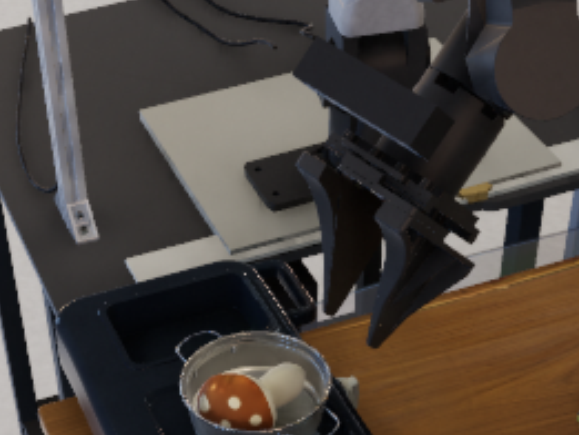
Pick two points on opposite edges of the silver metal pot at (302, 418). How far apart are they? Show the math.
Actual span ≈ 9.8 cm
Edge pixels: (184, 399), (332, 383)
Span in pixels = √((332 - 184)² + (399 - 383)²) = 149 px
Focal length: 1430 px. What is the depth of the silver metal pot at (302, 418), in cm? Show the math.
Distance from the camera = focal length · actual span / span in pixels = 1430 · 9.8 / 149 = 94.1 cm
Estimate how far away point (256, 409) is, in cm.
90.0
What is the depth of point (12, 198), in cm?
125.5
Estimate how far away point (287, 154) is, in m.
1.237
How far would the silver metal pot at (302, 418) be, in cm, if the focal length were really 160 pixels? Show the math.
Distance from the camera = focal length · actual span / span in pixels = 160 · 9.8 / 149 = 10.5 cm
